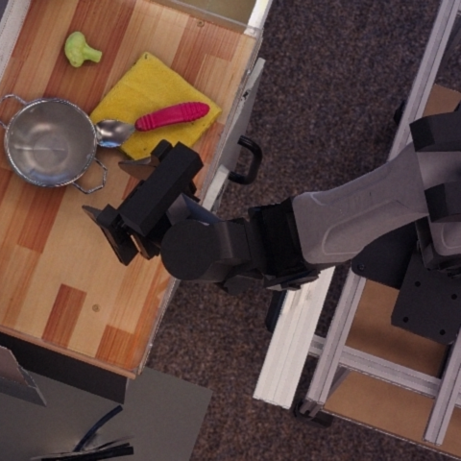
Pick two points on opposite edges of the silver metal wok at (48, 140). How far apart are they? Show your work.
True size ~ 9.7 cm
Opposite edges: (41, 187), (55, 98)
Apparent size = sqrt((55 - 41)**2 + (187 - 98)**2) = 90 px
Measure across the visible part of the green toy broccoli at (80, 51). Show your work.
True size ~ 2.8 cm
Opposite edges: (70, 63), (87, 45)
Apparent size = sqrt((87 - 70)**2 + (63 - 45)**2) = 25 px
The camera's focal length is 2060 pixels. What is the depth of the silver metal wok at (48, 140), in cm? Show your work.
Distance = focal length * true size / apparent size = 2060 * 9.7 / 90 = 222.0 cm
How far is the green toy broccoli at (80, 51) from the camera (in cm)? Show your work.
Distance = focal length * true size / apparent size = 2060 * 2.8 / 25 = 230.7 cm
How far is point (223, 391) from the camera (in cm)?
266.2
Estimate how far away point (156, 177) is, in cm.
193.3
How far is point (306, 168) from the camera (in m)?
2.73
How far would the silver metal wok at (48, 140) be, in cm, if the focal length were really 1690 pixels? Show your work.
Distance = focal length * true size / apparent size = 1690 * 9.7 / 90 = 182.1 cm
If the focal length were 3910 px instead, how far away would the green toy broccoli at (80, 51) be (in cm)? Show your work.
Distance = focal length * true size / apparent size = 3910 * 2.8 / 25 = 437.9 cm
